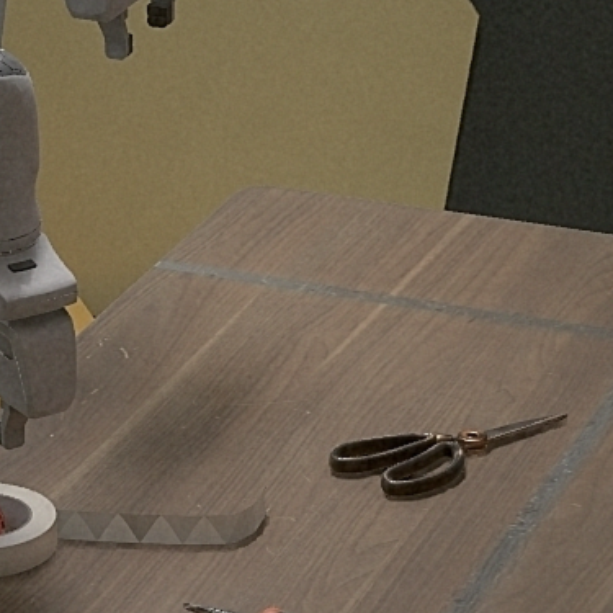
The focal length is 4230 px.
Q1. Tell which is farther away: the spot at column 381, row 368 or the spot at column 61, row 350.
A1. the spot at column 381, row 368

Q2. How far back from the lens is the spot at column 123, row 559?
A2. ~10.4 ft

Q3. Taking depth into account, what's the distance between the spot at column 484, row 370 and the spot at column 381, row 368?
A3. ~0.3 ft

Q4. How far is the spot at column 48, row 489 from where the picture was taken?
A4. ~10.8 ft

Q5. Tell me the distance between the camera and the spot at column 316, row 252.
A5. ~12.3 ft

Q6. Based on this photo, what's the distance between the spot at column 316, row 252 and the spot at column 196, row 519?
A6. ~2.0 ft

